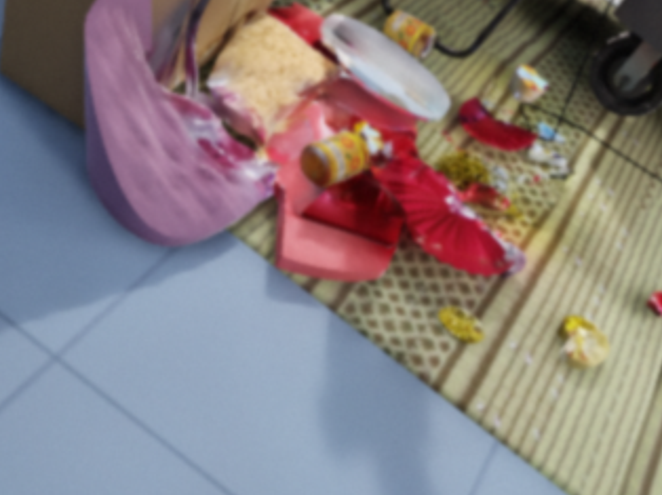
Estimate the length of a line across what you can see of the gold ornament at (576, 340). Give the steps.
Real size ≈ 7.6 cm
Edge pixels: (560, 324), (598, 362)
Size in the image = √((598 - 560)² + (362 - 324)²) = 54 px
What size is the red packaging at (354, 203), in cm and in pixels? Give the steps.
Real size ≈ 12.9 cm
Edge pixels: (322, 192), (404, 220)
Size in the image = √((404 - 322)² + (220 - 192)²) = 87 px
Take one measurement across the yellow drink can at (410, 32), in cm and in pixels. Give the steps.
Real size ≈ 10.0 cm
Edge pixels: (389, 17), (431, 48)
Size in the image = √((431 - 389)² + (48 - 17)²) = 52 px
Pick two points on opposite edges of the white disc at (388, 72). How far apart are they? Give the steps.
Real size ≈ 27.1 cm
Edge pixels: (324, 21), (442, 115)
Size in the image = √((442 - 324)² + (115 - 21)²) = 151 px
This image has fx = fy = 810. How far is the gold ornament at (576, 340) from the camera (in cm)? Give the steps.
Depth = focal length · real size / size in the image = 810 · 7.6 / 54 = 114.0 cm
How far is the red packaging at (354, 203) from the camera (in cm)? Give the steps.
Depth = focal length · real size / size in the image = 810 · 12.9 / 87 = 120.1 cm
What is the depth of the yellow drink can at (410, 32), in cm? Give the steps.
Depth = focal length · real size / size in the image = 810 · 10.0 / 52 = 155.8 cm
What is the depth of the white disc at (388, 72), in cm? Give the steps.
Depth = focal length · real size / size in the image = 810 · 27.1 / 151 = 145.4 cm
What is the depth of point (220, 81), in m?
1.231
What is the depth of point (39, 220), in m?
1.043
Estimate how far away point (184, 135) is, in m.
1.098
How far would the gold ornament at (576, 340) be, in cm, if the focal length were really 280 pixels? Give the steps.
Depth = focal length · real size / size in the image = 280 · 7.6 / 54 = 39.4 cm
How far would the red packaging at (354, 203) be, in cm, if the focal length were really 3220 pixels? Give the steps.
Depth = focal length · real size / size in the image = 3220 · 12.9 / 87 = 477.4 cm
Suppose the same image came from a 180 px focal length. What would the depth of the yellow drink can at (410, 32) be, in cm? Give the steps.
Depth = focal length · real size / size in the image = 180 · 10.0 / 52 = 34.6 cm
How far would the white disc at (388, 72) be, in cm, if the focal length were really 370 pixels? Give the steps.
Depth = focal length · real size / size in the image = 370 · 27.1 / 151 = 66.4 cm
